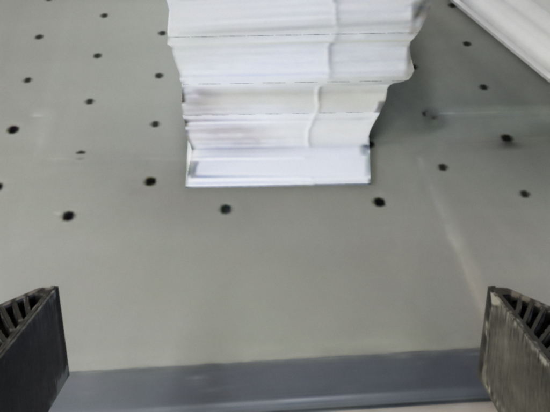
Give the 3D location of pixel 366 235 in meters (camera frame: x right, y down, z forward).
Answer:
(0.046, 0.015, 0.274)

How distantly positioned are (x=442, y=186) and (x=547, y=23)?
13.1cm

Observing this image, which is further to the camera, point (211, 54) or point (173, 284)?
point (173, 284)

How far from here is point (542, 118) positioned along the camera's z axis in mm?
319

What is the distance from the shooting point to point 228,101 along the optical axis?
26.7cm

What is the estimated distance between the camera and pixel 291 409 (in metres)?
0.229

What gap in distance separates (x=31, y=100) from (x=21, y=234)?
9.4 centimetres

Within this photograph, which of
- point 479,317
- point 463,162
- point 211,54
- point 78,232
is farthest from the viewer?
point 463,162

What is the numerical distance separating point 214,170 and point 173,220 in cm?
3.6

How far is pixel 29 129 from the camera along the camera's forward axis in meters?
0.309

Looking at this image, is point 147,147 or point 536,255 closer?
point 536,255

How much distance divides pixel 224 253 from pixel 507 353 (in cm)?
16.5

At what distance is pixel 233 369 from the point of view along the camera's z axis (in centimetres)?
23.8

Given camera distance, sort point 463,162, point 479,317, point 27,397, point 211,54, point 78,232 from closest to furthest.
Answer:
point 27,397
point 211,54
point 479,317
point 78,232
point 463,162

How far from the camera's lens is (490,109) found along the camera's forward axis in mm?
323

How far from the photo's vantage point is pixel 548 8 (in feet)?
1.058

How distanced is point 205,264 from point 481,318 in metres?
0.133

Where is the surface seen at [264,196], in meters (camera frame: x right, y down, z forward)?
(-0.006, -0.005, 0.286)

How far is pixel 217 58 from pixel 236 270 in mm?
101

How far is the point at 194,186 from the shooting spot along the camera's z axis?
287 millimetres

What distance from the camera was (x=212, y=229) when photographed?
27.5cm

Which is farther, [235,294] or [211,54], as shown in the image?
[235,294]

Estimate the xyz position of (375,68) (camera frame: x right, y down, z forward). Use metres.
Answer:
(0.044, -0.060, 0.234)
